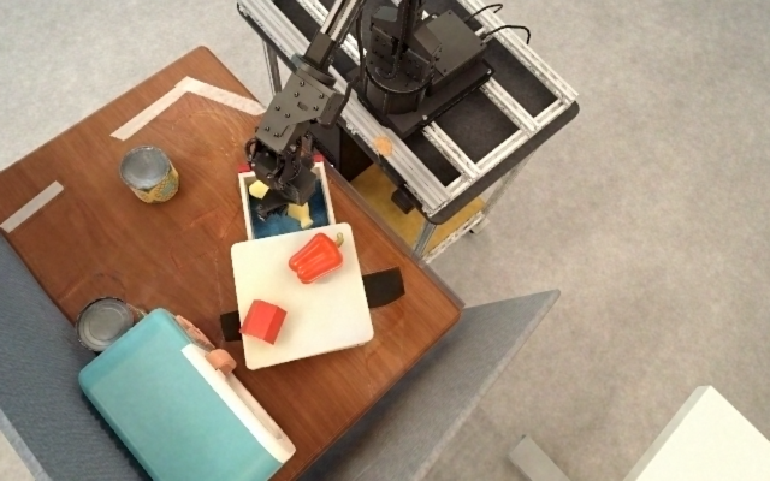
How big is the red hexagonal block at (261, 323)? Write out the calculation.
Actual size ≈ 4.2 cm
Edges: (255, 340), (270, 304)
Size in pixels = √((270 - 255)² + (340 - 304)²) = 39 px
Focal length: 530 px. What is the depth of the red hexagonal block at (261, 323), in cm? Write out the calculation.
Distance from the camera = focal length × actual size / size in pixels = 530 × 4.2 / 39 = 57.1 cm
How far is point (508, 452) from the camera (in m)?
1.309
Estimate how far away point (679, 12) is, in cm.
184.6
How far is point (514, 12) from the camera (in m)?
1.780
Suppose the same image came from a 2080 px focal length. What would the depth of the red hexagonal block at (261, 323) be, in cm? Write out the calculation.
Distance from the camera = focal length × actual size / size in pixels = 2080 × 4.2 / 39 = 224.0 cm
